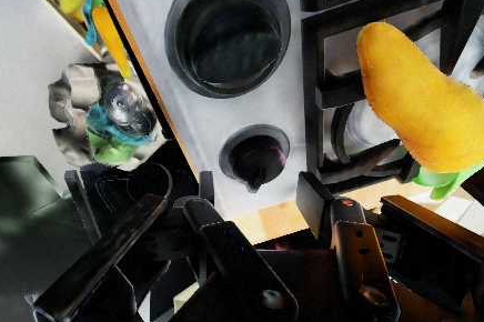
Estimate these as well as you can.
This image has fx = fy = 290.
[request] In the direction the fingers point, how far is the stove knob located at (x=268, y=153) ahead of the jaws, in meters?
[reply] 0.009 m
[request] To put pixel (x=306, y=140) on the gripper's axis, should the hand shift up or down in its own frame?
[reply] Up
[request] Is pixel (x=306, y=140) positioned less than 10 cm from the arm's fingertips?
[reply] Yep
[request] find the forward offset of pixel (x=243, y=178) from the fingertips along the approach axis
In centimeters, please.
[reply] 1.5 cm
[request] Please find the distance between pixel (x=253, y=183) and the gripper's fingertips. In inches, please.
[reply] 0.4 in
